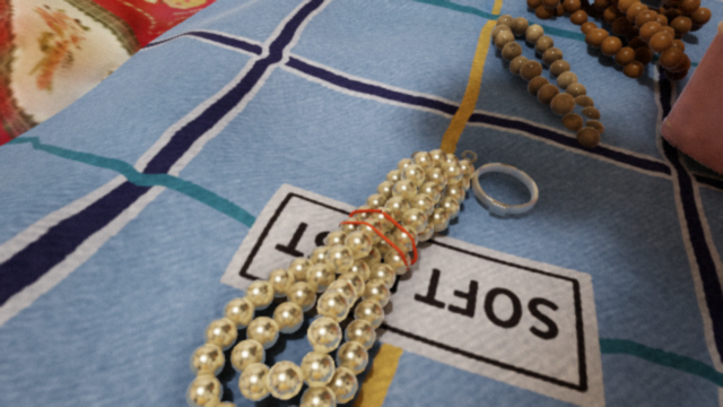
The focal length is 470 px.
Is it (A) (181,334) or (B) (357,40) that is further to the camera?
(B) (357,40)

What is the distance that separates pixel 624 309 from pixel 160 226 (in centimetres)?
12.5

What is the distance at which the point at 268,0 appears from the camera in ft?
0.718

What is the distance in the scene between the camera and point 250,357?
9.6 cm

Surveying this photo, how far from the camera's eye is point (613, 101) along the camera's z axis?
19.6 centimetres

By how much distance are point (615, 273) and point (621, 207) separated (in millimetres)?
32

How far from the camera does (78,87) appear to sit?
7.80 inches

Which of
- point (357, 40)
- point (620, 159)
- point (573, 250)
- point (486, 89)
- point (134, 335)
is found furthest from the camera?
point (357, 40)

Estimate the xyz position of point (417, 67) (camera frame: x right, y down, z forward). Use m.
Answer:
(0.022, -0.055, 0.190)

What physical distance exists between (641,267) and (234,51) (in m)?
0.162

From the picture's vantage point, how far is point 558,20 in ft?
0.747

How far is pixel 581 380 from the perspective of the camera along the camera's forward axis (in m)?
0.111

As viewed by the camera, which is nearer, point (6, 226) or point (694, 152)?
point (6, 226)

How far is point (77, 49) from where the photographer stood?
211 mm

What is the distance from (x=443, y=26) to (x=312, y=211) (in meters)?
0.132

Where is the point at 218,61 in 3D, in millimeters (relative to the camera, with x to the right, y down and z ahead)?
(-55, -54, 181)

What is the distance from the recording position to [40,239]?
109 mm
